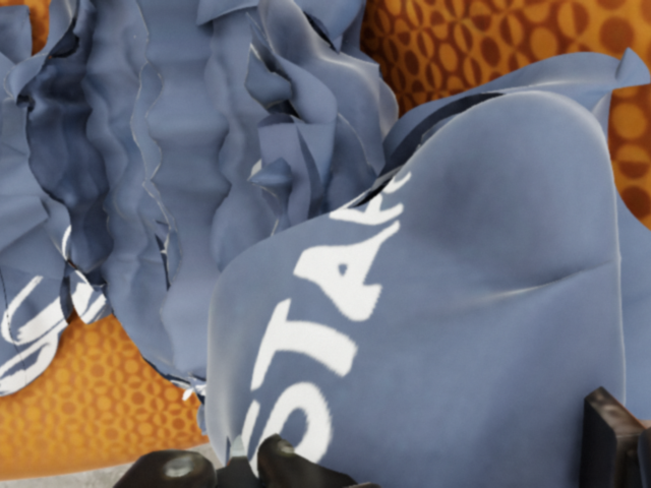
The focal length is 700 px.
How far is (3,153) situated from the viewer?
1.624 ft

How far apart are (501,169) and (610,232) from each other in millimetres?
28

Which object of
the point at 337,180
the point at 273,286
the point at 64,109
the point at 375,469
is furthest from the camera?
the point at 64,109

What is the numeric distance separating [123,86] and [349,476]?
468 millimetres

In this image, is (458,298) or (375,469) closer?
(375,469)

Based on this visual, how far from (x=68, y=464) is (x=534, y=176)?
23.84 inches

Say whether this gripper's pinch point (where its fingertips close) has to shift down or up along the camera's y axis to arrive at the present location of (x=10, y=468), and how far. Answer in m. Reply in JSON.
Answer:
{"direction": "down", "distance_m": 0.167}

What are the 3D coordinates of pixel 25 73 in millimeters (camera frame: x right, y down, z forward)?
(-201, -114, 465)

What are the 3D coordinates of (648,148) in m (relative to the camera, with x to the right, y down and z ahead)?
(0.113, -0.033, 0.246)

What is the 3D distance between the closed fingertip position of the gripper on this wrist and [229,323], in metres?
0.05

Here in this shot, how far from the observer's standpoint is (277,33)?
0.24m

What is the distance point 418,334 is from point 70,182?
0.45m

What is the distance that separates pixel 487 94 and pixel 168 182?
0.22m

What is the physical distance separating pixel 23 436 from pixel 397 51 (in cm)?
48.8

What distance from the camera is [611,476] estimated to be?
0.13 m

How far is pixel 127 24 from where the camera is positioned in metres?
0.51

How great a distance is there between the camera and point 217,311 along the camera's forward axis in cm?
18.5

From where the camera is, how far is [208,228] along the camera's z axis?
0.39m

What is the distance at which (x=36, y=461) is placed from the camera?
62.9 centimetres

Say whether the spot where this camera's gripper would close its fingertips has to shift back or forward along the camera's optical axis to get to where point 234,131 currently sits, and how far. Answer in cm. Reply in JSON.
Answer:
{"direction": "forward", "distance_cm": 19.4}

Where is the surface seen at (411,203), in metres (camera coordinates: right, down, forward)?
(0.020, -0.009, 0.164)

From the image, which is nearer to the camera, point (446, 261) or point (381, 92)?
point (446, 261)

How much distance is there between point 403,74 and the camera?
354mm

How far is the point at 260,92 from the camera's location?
20.8cm

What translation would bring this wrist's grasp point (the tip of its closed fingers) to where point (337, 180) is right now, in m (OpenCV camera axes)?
(-0.022, -0.056, 0.054)

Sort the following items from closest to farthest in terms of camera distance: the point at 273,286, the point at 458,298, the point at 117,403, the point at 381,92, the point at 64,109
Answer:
the point at 458,298 → the point at 273,286 → the point at 381,92 → the point at 64,109 → the point at 117,403

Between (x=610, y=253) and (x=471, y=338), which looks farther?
(x=610, y=253)
